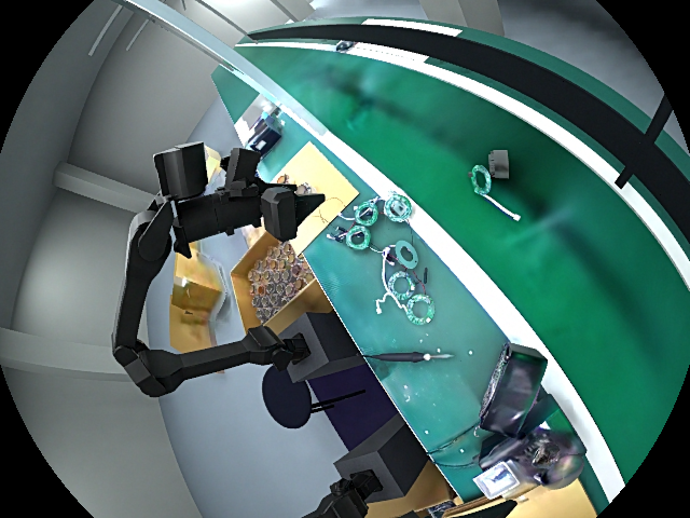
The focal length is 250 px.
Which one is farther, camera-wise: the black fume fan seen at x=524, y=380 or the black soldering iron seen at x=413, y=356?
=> the black soldering iron
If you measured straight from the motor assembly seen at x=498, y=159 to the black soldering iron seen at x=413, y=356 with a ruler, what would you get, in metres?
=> 0.398 meters
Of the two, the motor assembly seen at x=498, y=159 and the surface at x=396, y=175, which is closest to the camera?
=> the motor assembly seen at x=498, y=159
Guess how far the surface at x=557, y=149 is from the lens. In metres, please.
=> 0.345 meters
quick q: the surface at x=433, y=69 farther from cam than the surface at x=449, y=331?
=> yes
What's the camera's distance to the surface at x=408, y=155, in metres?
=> 0.544 meters
